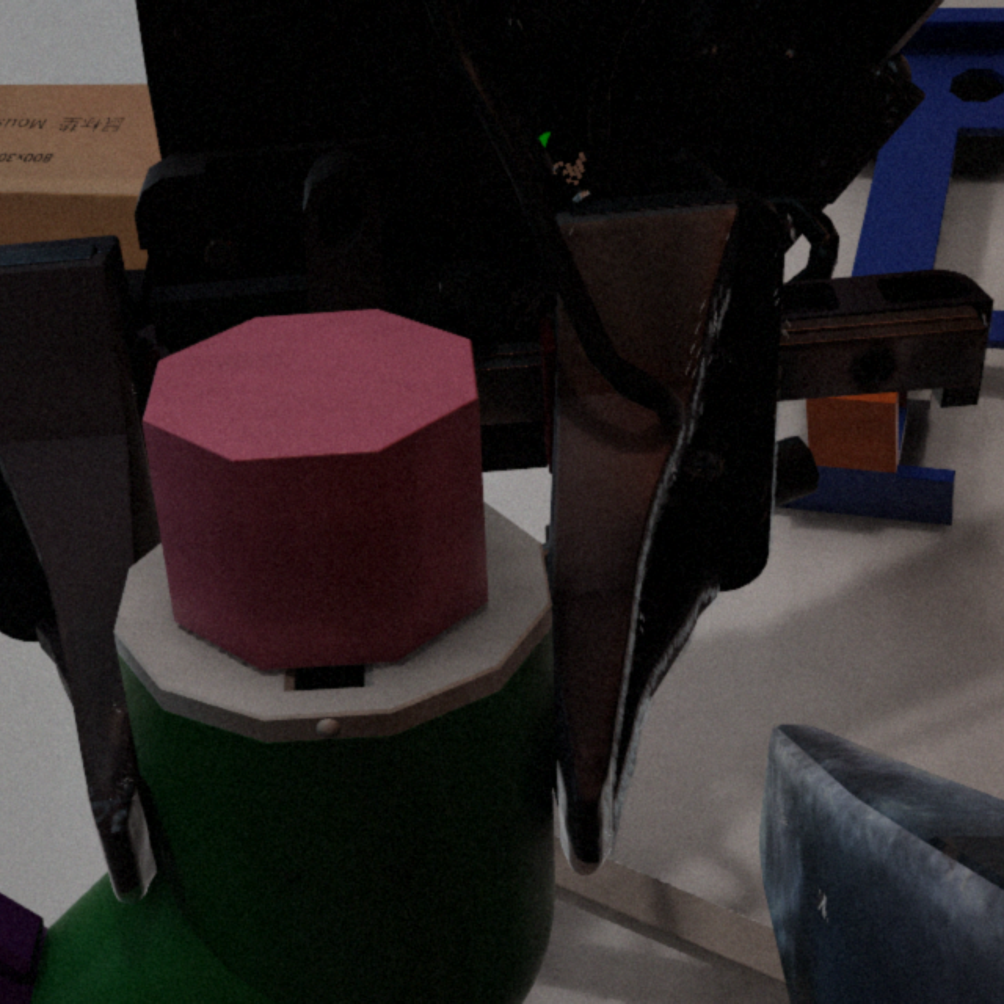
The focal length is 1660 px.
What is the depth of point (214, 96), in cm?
22.5
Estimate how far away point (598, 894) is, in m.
0.427
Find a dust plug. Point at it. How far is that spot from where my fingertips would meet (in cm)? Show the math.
Where the fingertips would meet: at (375, 770), depth ≈ 10.4 cm
Dust plug: at (338, 461), depth ≈ 14.0 cm
Forward = object depth − fingertip depth = 14.0 − 10.4 = 3.6 cm
Right of the fingertips ≈ -0.3 cm
Down from the fingertips ≈ -2.0 cm
Straight-line distance = √(forward² + right² + down²) = √(3.6² + (-0.3)² + (-2.0)²) = 4.1 cm
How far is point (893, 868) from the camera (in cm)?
7.9
